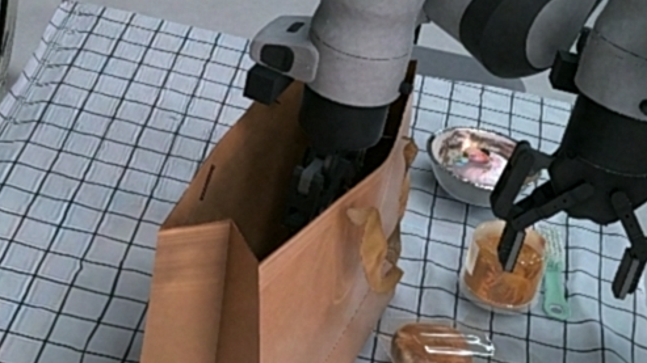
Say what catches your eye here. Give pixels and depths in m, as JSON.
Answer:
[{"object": "bread bun", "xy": [446, 354], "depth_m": 1.657}, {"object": "green brush", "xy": [549, 302], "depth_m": 1.839}]

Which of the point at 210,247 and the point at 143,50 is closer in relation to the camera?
the point at 210,247

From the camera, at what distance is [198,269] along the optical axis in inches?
54.72

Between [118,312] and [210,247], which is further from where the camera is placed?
[118,312]

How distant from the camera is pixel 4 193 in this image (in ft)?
5.96

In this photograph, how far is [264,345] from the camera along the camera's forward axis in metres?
1.39

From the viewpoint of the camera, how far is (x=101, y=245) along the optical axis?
5.821 ft

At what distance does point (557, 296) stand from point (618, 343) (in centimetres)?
8.8

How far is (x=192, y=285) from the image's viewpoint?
54.95 inches

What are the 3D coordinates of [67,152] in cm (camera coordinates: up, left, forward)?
(3.2, 28.6, 191.1)

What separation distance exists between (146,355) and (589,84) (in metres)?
0.43

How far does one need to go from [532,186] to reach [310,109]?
2.090 ft

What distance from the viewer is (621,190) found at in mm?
1337

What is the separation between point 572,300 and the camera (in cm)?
185.1

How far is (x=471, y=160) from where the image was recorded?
1.97 metres

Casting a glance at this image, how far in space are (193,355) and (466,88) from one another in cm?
87.9

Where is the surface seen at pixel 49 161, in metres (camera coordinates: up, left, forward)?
(0.021, 0.302, 1.887)
